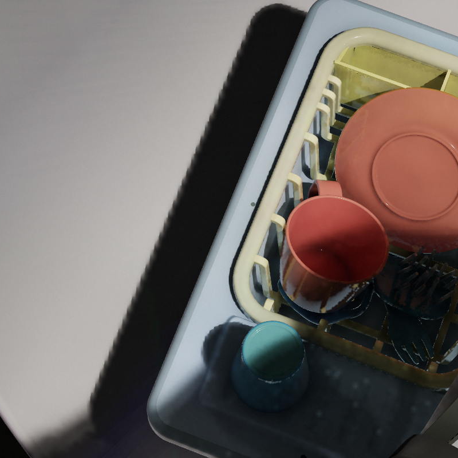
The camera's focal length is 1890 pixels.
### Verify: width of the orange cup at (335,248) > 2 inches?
yes

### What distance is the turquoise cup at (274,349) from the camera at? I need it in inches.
approximately 36.9 inches

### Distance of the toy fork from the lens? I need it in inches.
approximately 41.4 inches

